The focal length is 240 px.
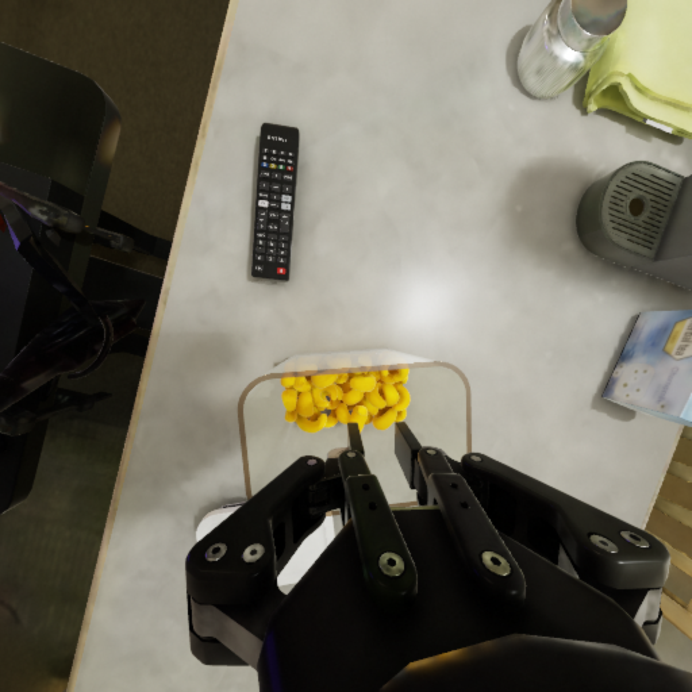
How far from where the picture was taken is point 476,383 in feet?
1.09

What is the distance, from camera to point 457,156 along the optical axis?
0.993ft

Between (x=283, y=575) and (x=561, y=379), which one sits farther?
(x=561, y=379)

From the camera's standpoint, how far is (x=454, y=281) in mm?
316

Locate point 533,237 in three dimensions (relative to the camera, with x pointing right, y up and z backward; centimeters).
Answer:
(24.6, 14.3, -32.0)

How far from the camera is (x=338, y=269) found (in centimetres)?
30.3

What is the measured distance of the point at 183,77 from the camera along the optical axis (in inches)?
36.61

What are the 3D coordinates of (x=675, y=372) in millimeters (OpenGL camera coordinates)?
(388, -31, -287)

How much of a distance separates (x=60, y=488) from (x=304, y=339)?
148.5 centimetres

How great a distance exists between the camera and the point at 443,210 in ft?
1.01

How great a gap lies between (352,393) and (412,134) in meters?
0.32

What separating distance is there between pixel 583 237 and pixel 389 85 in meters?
0.31

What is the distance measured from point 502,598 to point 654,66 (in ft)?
1.82

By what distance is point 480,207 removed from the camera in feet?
1.02

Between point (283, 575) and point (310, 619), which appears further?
point (283, 575)

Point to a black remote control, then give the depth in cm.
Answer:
(281,166), 26.5 cm

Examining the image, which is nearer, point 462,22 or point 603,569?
point 603,569

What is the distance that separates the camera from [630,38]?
0.27m

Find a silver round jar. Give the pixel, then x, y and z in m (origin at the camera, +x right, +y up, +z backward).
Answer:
(552, 53), at (0.222, 0.315, -0.263)
